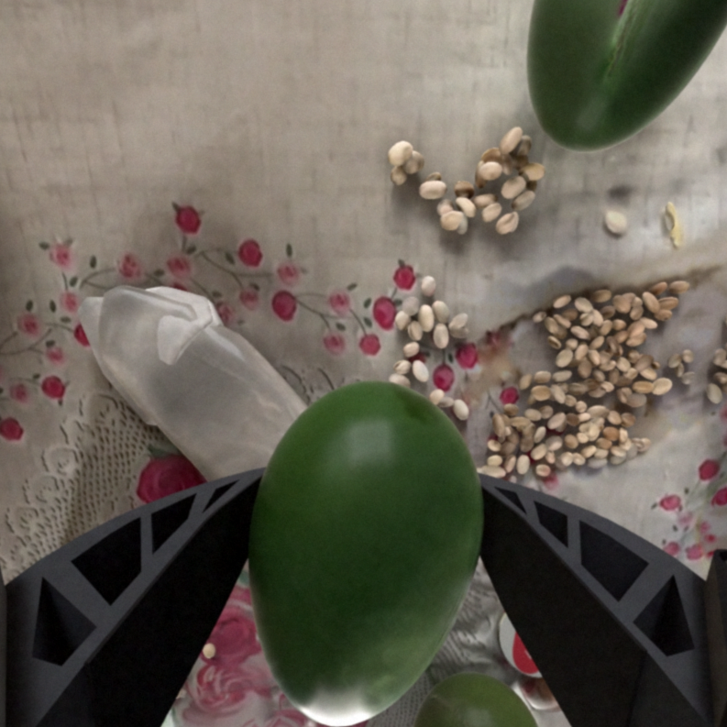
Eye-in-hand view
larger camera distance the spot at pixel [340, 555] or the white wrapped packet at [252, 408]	the white wrapped packet at [252, 408]
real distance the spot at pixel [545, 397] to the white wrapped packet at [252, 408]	134 mm
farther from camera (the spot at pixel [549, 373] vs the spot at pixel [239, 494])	the spot at pixel [549, 373]
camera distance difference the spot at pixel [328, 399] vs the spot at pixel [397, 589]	23 mm
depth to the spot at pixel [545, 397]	159 mm
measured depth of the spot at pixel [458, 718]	163 mm
